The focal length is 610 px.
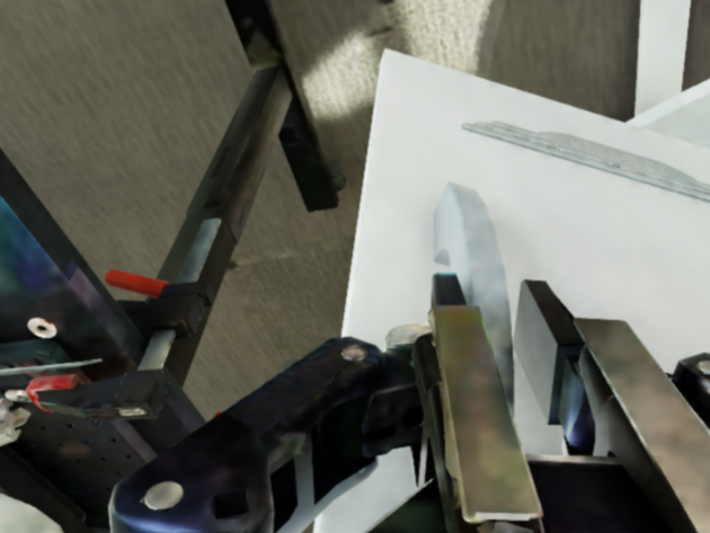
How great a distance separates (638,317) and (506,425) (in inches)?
6.33

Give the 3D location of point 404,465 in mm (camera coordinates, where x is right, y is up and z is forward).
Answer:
(12, -51, 156)

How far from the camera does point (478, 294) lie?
165 millimetres

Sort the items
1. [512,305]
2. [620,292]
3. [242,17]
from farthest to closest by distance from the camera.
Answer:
[242,17]
[620,292]
[512,305]

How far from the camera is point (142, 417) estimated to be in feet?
1.40

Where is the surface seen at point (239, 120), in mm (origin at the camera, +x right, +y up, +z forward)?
(-181, 229, 959)

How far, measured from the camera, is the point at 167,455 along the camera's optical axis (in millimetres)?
92

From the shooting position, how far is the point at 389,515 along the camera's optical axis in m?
0.09

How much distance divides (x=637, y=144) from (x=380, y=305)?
8.50 inches

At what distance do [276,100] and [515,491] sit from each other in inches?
40.37

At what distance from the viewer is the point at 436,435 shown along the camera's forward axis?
0.09 meters

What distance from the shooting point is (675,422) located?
89 mm

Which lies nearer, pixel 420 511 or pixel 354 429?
pixel 420 511

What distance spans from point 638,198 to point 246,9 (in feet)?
2.94

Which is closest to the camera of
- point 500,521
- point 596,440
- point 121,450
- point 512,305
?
point 500,521

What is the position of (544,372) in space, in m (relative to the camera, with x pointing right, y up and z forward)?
(0.044, -0.025, 0.143)

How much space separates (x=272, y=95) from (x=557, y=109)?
0.76 metres

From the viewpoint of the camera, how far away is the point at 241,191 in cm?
85.1

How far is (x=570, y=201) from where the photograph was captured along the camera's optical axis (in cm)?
27.1

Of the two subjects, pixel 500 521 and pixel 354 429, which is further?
pixel 354 429

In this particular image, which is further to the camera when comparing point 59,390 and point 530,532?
point 59,390

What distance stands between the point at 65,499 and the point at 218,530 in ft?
1.93

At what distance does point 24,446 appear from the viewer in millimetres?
521
